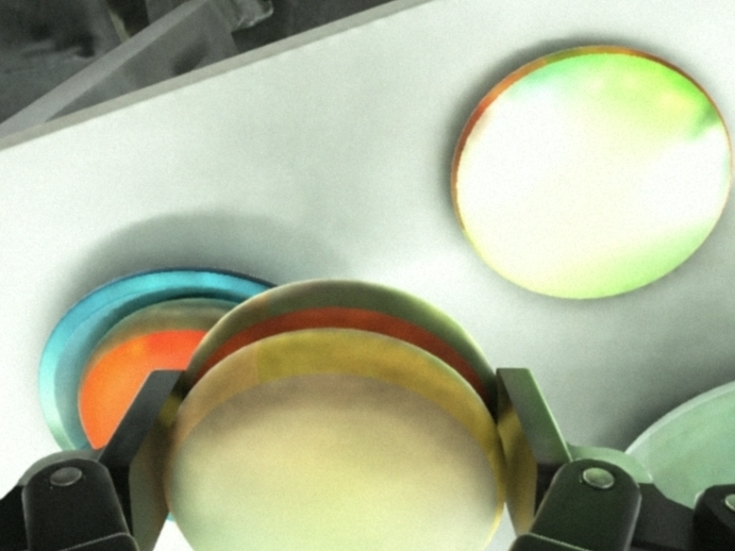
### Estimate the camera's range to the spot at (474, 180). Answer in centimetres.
19 cm

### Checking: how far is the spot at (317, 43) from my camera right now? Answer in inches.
7 in

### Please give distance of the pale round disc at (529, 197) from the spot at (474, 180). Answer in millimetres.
15 mm

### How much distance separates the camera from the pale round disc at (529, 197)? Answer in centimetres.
19 cm

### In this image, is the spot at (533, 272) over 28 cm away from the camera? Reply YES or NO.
NO

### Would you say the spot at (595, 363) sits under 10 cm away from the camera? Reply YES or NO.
NO

